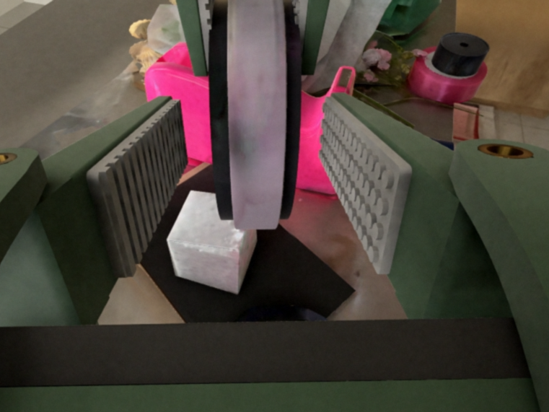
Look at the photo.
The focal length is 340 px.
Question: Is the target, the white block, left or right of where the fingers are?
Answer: Going by the photo, left.

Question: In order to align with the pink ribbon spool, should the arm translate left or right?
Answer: It's right for the pink ribbon spool.

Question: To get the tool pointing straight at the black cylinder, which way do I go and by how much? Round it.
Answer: Correction is 0.21 metres to the right and 0.01 metres up.

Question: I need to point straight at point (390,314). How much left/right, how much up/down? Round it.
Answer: Adjust 0.10 metres to the right and 0.15 metres down.

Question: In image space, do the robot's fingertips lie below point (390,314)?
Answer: No.

